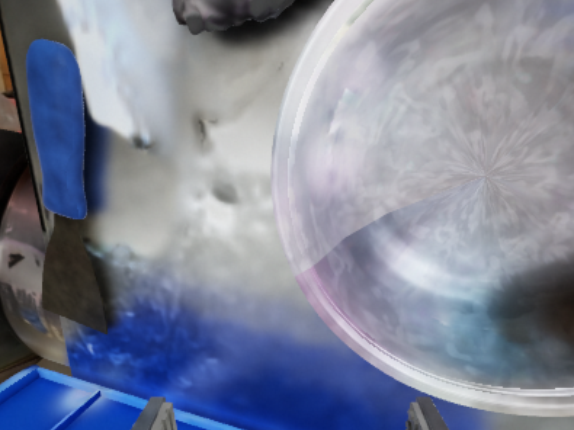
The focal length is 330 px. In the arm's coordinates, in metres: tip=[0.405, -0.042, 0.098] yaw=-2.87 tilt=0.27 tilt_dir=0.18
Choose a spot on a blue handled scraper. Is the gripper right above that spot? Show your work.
Blue handled scraper: at (54, 112)
Spot straight below the gripper: (330, 292)
Offset right in the image ≈ -0.163 m
Offset up in the image ≈ 0.104 m
Image right, in the arm's axes = (cos(yaw), sin(yaw)) = (cos(-2.87), sin(-2.87)) = (-0.963, -0.268)
Image up, in the arm's axes = (-sin(yaw), cos(yaw)) = (0.268, -0.963)
Move = offset right × image right + offset up × image up = -0.163 × (-0.963, -0.268) + 0.104 × (0.268, -0.963) = (0.185, -0.056) m
Target = tip + move = (0.405, -0.042) + (0.185, -0.056) = (0.590, -0.098) m
Length of the move = √(0.185² + (-0.056)²) = 0.193 m
Lined up (within 0.02 m)? 0.193 ≥ 0.02, so no
